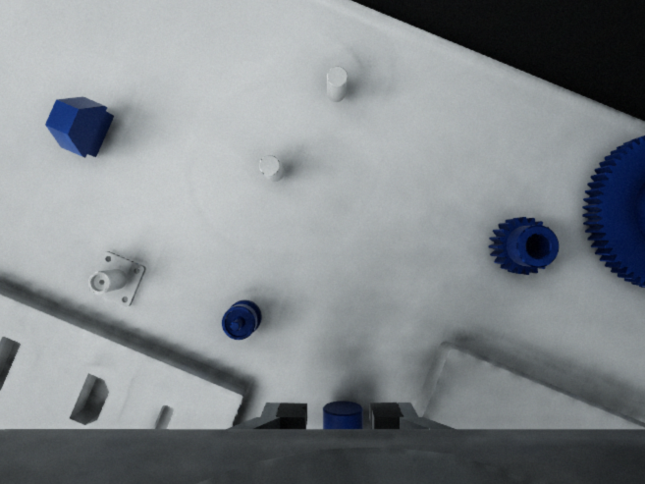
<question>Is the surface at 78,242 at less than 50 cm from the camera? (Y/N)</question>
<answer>Y</answer>
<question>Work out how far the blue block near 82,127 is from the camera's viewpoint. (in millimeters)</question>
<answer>The z-distance from the camera to the blue block near 82,127 is 173 mm.</answer>
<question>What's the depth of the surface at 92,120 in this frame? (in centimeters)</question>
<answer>The surface at 92,120 is at a depth of 17.7 cm.</answer>
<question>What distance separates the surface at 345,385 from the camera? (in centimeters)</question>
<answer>Looking through the camera, the surface at 345,385 is about 19.4 cm away.</answer>
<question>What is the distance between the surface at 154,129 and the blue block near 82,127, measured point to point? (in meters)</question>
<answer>From the surface at 154,129 to the blue block near 82,127 it is 0.028 m.</answer>
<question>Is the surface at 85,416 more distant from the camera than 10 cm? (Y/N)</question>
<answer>Y</answer>
